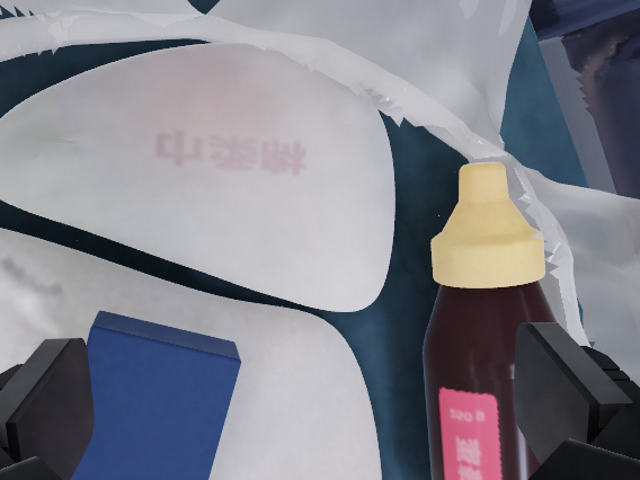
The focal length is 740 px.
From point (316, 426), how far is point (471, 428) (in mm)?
61

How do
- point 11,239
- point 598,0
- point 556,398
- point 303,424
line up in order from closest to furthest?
point 556,398
point 11,239
point 303,424
point 598,0

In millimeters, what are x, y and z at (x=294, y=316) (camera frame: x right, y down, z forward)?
(-11, 31, 307)

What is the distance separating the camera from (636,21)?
0.53m

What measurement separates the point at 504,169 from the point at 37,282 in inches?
7.02

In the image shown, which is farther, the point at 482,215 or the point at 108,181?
the point at 482,215

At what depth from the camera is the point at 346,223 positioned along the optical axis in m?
0.28

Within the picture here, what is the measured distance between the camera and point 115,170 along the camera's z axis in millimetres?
248

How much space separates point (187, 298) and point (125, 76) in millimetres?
89

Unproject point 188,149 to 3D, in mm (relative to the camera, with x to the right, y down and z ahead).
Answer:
(-45, -31, 252)

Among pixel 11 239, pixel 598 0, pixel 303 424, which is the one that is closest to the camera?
pixel 11 239

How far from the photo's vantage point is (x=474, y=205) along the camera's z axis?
28.3 centimetres

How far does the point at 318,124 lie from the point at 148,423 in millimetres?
119

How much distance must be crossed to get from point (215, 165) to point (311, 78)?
49mm

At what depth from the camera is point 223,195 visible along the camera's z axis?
0.26 meters

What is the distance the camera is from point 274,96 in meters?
0.26

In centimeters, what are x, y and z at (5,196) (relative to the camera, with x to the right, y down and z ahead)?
(-10.8, -1.5, 25.1)

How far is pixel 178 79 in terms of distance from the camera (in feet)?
0.84

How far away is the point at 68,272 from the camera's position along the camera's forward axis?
27.1cm

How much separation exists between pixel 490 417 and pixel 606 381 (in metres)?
0.16

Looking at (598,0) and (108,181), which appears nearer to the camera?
(108,181)

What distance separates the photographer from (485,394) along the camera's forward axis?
27.5 centimetres
